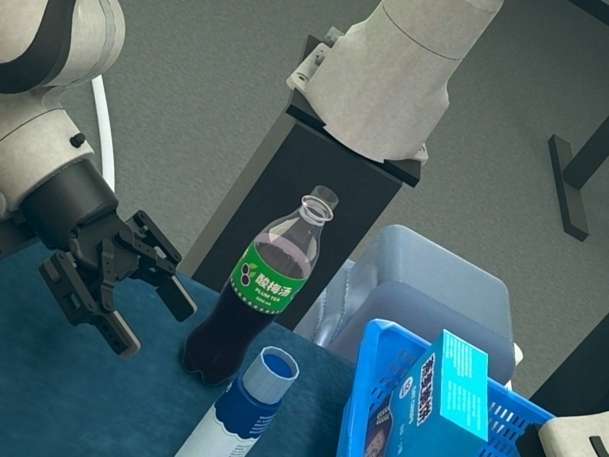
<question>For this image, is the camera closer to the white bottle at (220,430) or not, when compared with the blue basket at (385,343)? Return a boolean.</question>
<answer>True</answer>
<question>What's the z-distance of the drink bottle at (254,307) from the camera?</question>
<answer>Approximately 1215 mm</answer>
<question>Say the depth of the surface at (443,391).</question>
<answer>Approximately 1180 mm</answer>
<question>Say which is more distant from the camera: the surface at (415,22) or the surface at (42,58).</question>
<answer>The surface at (415,22)</answer>
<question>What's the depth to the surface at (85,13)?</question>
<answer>Approximately 1034 mm</answer>
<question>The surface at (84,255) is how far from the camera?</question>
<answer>Approximately 1081 mm</answer>
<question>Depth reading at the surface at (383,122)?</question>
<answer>Approximately 1427 mm</answer>
